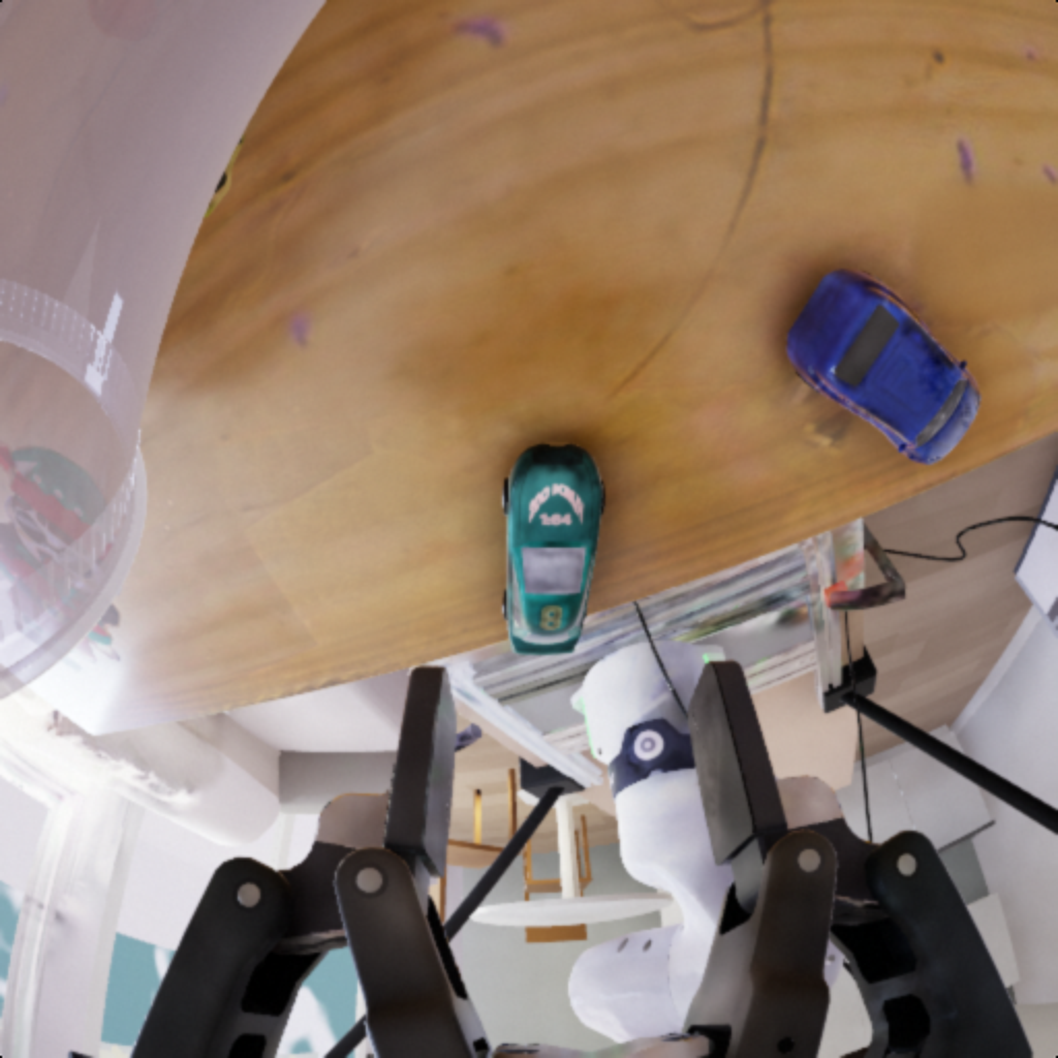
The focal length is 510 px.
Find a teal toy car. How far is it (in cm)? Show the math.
Pixel: (542, 612)
Edge pixels: (506, 548), (596, 548)
Span in the image = 596 - 506 = 90 px
True span ≈ 2.3 cm
Distance = focal length · true span / span in the image = 510 · 2.3 / 90 = 13.0 cm
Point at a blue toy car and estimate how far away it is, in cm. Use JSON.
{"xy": [932, 403], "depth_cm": 9.2}
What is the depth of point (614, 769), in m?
0.46
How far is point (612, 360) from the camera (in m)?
0.11
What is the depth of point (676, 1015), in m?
0.26
